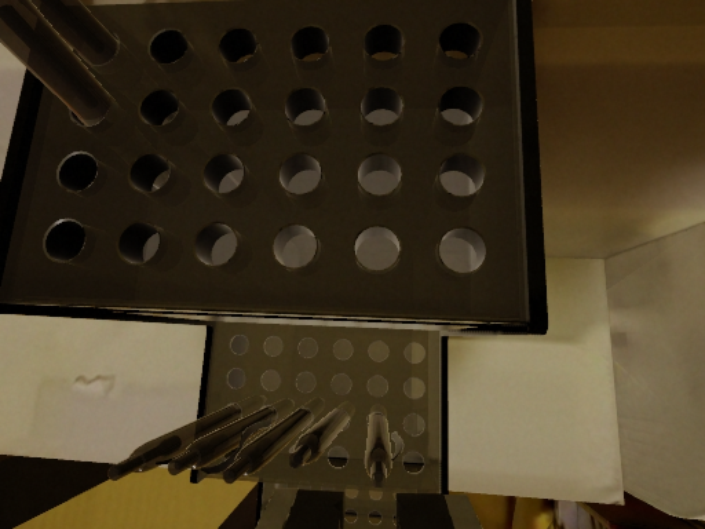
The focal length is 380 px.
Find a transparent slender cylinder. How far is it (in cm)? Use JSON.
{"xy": [280, 434], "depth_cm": 16.3}
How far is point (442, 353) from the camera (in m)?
0.208
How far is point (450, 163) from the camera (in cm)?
10.0
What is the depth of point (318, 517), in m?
0.069
